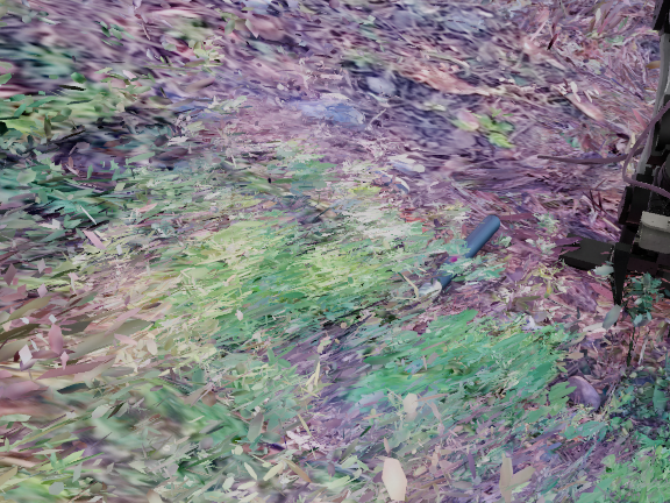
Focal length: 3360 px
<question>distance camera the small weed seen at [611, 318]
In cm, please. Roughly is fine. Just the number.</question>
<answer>435</answer>
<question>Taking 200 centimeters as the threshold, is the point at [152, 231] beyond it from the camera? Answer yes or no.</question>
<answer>yes</answer>
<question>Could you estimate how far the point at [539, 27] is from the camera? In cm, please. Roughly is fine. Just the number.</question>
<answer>534</answer>
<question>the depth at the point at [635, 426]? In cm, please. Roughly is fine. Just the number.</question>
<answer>425</answer>
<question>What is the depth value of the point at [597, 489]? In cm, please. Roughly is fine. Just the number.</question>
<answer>395</answer>
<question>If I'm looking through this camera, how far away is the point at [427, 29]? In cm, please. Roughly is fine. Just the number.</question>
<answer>523</answer>
